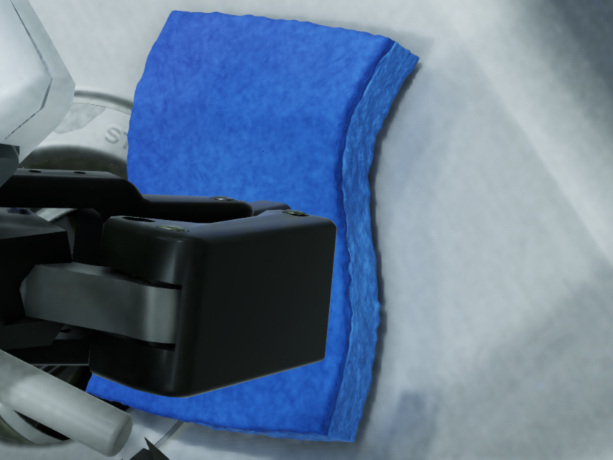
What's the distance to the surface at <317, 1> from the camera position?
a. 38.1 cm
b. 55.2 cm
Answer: b.
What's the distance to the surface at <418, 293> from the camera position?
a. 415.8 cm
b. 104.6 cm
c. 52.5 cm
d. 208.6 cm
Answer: c.
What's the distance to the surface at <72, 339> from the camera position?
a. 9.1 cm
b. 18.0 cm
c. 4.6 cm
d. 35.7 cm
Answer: d.
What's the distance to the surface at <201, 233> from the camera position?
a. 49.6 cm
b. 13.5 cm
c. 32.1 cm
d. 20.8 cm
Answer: c.
